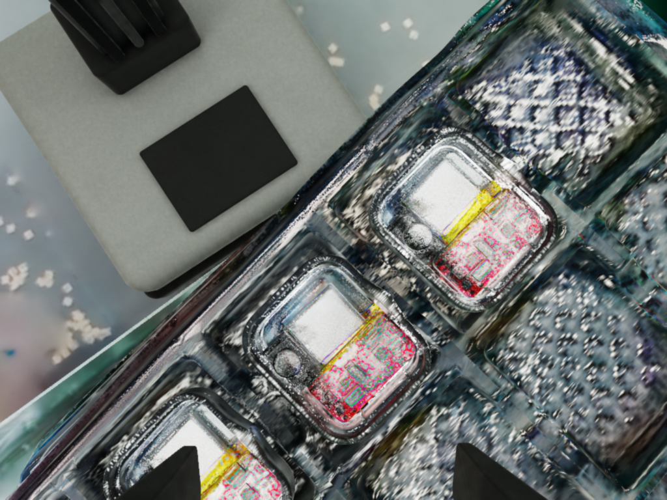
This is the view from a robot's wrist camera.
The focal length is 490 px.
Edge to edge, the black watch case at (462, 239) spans 4.4 cm.
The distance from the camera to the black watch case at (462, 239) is 13.5 cm.
